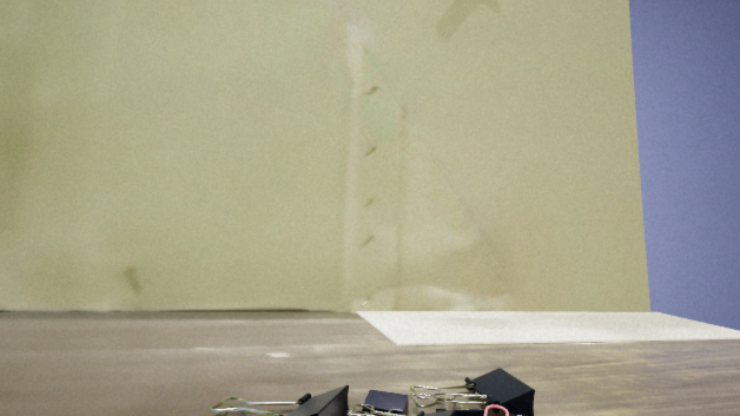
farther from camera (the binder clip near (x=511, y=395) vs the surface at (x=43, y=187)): The surface at (x=43, y=187).
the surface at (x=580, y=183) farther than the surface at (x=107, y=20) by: 90 mm.
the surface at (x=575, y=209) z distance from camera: 561 mm.
